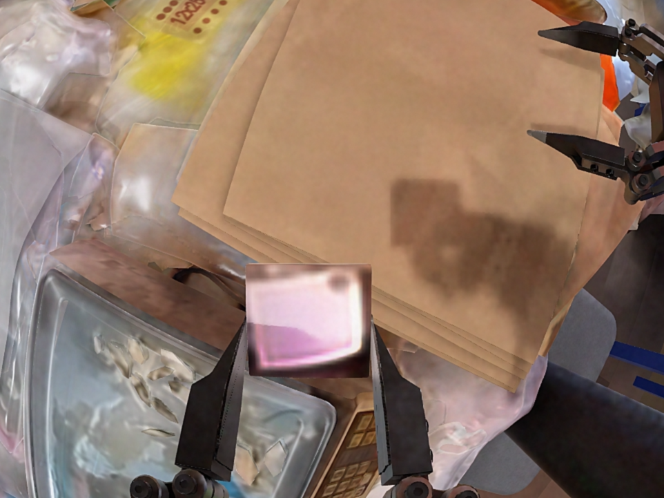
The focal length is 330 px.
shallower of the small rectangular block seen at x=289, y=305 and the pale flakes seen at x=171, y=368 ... the small rectangular block
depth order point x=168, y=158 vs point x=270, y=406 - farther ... point x=168, y=158
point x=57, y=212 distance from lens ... 22 centimeters
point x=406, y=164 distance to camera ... 23 centimeters
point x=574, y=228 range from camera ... 23 centimeters
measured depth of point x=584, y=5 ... 22 centimeters
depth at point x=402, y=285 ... 23 centimeters
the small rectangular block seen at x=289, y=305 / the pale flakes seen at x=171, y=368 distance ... 12 centimeters
